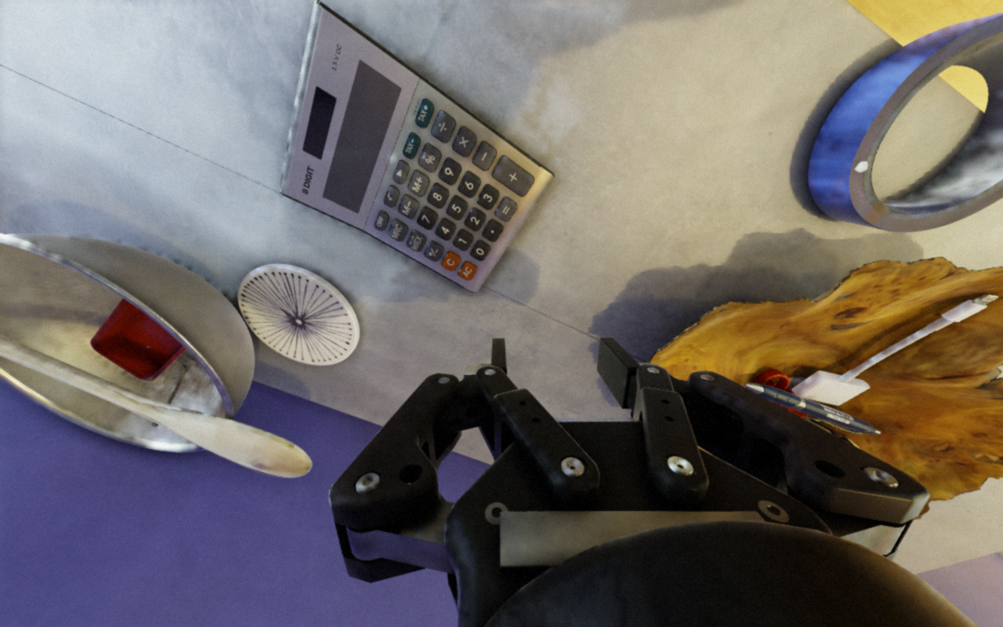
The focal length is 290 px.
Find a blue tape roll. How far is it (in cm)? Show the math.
Position in the image: (968, 179)
Edge pixels: (905, 45), (905, 232)
Size in the image = 232 - 45 = 187 px
True size ≈ 9.4 cm
Distance from the camera = focal length * true size / size in the image = 290 * 9.4 / 187 = 14.6 cm
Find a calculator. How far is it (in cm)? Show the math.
Position in the image: (461, 197)
Edge pixels: (344, 223), (437, 85)
Size in the image = sqrt((437 - 344)^2 + (223 - 85)^2) = 166 px
True size ≈ 10.3 cm
Distance from the camera = focal length * true size / size in the image = 290 * 10.3 / 166 = 18.0 cm
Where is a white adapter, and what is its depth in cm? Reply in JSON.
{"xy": [833, 388], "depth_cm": 22.9}
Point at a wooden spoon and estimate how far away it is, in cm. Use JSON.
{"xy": [264, 460], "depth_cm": 24.2}
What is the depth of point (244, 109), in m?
0.184
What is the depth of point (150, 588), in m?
0.208
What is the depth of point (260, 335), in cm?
27.2
